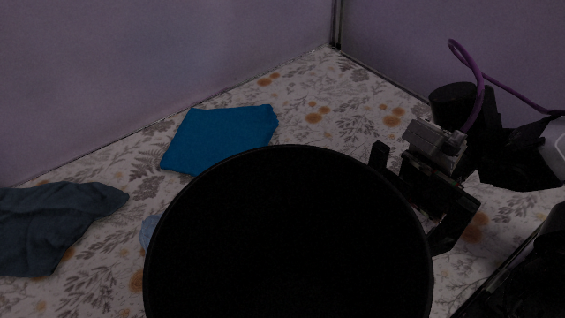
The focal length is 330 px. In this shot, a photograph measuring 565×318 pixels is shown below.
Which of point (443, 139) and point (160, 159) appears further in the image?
point (160, 159)

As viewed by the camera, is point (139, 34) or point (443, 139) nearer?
point (443, 139)

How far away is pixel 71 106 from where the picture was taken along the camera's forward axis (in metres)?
0.714

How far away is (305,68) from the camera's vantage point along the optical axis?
3.096 ft

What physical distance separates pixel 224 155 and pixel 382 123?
37.0 centimetres

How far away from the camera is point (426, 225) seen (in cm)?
59.0

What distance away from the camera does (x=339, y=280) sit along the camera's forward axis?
495mm

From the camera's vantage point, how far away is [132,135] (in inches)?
31.22

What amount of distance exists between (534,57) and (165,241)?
2.446 feet

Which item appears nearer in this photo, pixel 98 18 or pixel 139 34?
pixel 98 18

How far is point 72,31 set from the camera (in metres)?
0.635

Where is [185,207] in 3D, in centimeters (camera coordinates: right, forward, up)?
(-9.6, 33.1, -4.8)

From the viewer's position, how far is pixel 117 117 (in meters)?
0.790

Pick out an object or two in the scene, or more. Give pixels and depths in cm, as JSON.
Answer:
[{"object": "grey blue crumpled cloth", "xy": [47, 224], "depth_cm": 61.7}]

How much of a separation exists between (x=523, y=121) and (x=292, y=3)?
628 mm

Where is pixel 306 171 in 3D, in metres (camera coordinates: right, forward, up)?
(0.028, 0.378, -0.015)

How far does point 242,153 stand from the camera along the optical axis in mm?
354

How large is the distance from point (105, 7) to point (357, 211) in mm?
616
